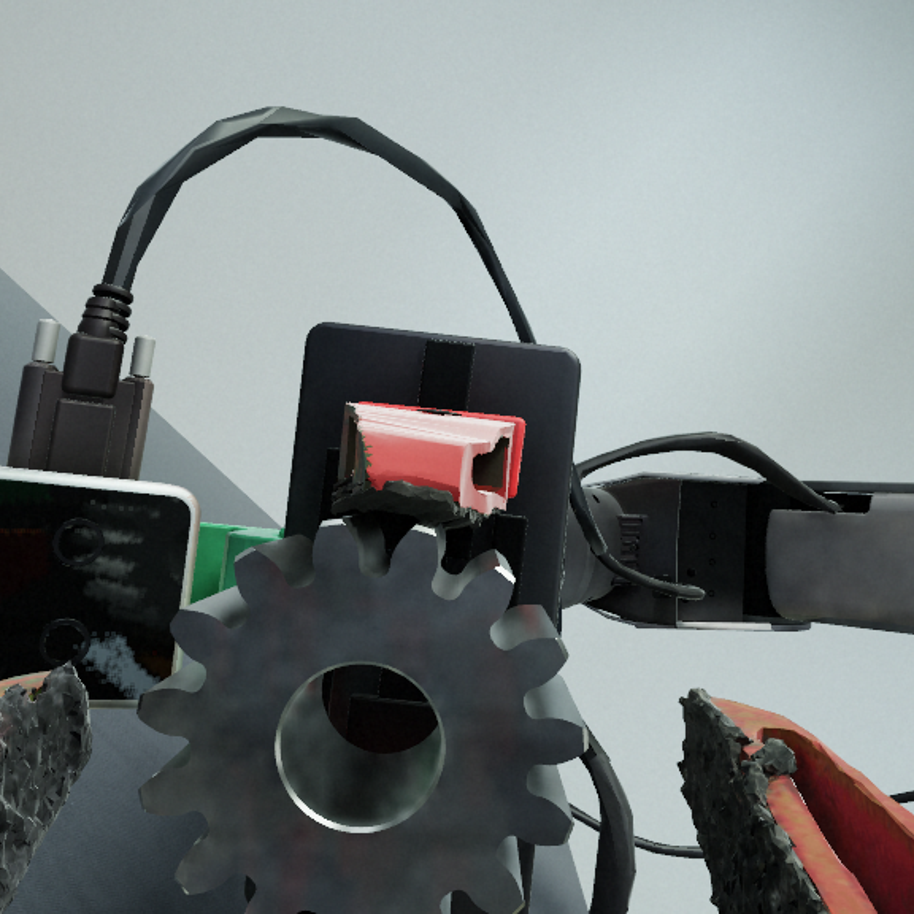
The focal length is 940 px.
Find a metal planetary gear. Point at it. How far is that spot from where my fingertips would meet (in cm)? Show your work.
Where the fingertips would meet: pixel (392, 745), depth ≈ 9.6 cm
Metal planetary gear: pixel (389, 829), depth ≈ 8.7 cm
Forward = object depth − fingertip depth = 8.7 − 9.6 = -0.9 cm
Right of the fingertips ≈ 0.1 cm
Down from the fingertips ≈ 0.5 cm
Total distance = √(forward² + right² + down²) = √((-0.9)² + 0.1² + 0.5²) = 1.0 cm
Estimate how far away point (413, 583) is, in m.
0.088
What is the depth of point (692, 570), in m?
0.512
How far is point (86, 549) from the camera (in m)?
0.169
